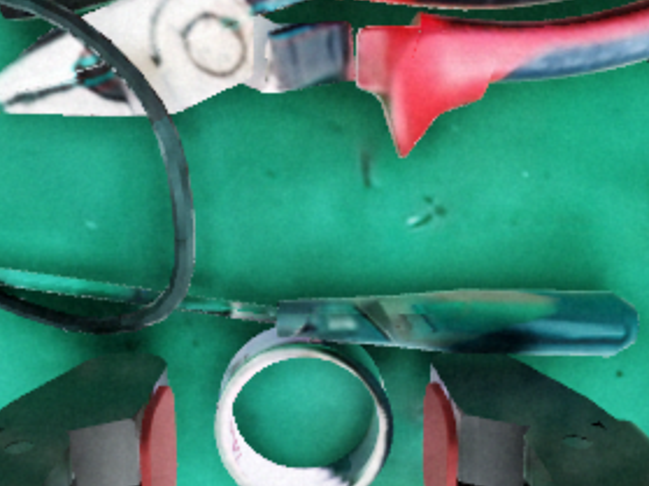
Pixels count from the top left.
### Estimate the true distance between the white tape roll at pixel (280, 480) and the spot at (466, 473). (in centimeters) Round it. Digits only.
7

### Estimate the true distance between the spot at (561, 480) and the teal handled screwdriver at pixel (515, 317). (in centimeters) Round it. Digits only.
6

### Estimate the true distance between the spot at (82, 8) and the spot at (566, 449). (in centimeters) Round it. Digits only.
16

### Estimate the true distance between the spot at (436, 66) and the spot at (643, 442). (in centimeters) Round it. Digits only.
10

